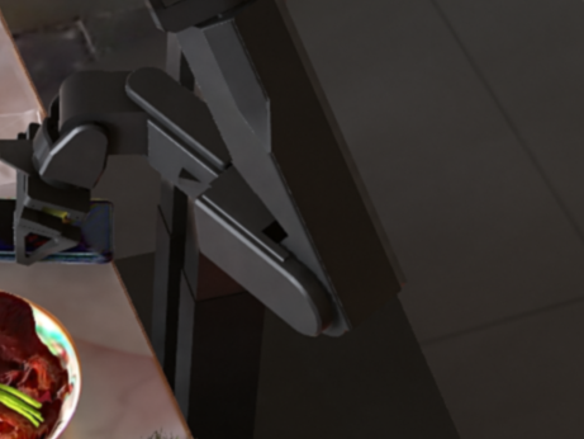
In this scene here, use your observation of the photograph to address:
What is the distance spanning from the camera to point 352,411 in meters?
3.325

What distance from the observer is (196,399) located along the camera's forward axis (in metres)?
3.088

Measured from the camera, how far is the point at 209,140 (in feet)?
8.495

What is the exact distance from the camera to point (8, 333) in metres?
2.689

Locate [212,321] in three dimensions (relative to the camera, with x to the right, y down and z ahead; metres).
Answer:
(-0.085, 0.109, 2.995)

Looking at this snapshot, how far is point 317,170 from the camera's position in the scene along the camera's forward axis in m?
2.449

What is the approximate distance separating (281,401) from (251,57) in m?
1.008

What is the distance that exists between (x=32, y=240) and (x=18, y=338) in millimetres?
124

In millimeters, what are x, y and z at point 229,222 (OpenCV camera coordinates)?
(-56, 3, 2529)

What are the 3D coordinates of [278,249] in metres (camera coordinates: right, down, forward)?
(-0.012, 0.027, 2.503)

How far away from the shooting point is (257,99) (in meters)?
2.404

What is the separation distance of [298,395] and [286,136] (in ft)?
3.136

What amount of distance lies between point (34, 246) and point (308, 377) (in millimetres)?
673

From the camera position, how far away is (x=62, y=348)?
2668mm

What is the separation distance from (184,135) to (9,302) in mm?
253

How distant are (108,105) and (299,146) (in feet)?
0.894

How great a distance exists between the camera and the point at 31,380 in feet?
8.660

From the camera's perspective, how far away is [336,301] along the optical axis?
2.494m
